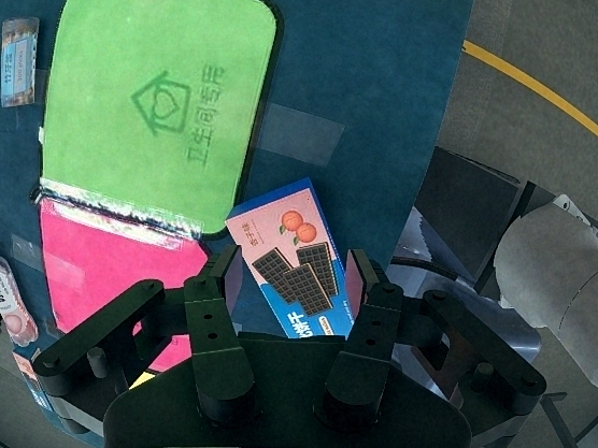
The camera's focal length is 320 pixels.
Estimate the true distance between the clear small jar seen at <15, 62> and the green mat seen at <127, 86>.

about 168 mm

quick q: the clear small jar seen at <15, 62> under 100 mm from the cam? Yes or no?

no

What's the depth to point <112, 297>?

about 431 mm

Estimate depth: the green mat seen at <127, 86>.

about 312 mm

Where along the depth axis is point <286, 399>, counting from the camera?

about 65 mm

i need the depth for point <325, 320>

about 380 mm

